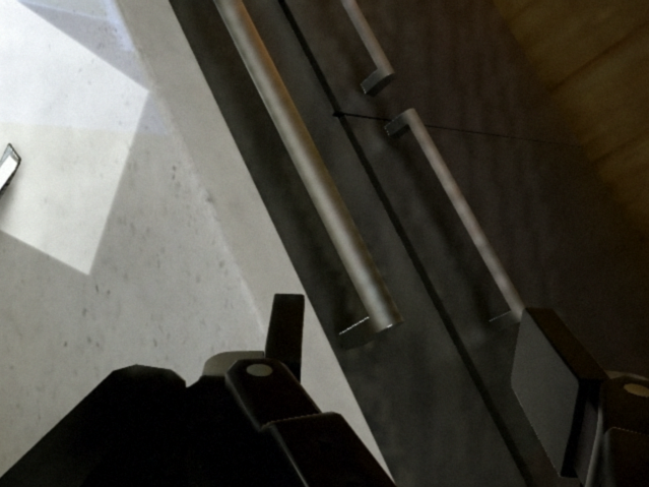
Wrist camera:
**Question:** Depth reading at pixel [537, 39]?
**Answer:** Roughly 113.1 cm.

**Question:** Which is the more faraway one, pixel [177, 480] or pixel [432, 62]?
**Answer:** Pixel [432, 62] is farther.

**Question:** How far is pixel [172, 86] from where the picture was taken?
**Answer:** It's about 33.9 cm away.

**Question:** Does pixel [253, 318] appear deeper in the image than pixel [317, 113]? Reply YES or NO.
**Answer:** NO

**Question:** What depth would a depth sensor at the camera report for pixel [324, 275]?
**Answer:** Pixel [324, 275] sits about 38.9 cm away.

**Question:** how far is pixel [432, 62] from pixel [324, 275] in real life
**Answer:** Straight line: 37.9 cm.

